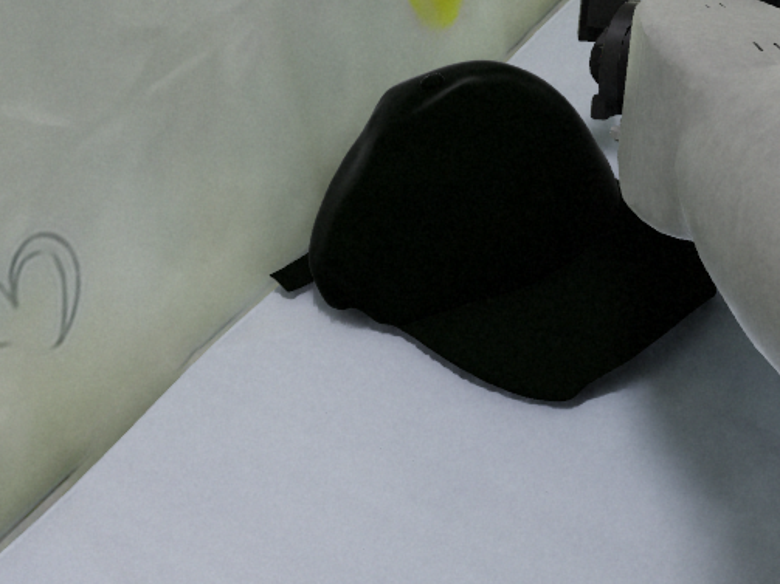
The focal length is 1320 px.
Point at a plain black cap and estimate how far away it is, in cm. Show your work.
Location: (517, 219)
Edges: (352, 146), (659, 337)
Size in the image = √((659 - 352)² + (337 - 146)²) = 362 px
Real size ≈ 22.3 cm
Distance = focal length · real size / size in the image = 1320 · 22.3 / 362 = 81.3 cm
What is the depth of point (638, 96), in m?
0.615
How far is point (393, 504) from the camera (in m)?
0.715
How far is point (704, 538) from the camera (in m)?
0.670
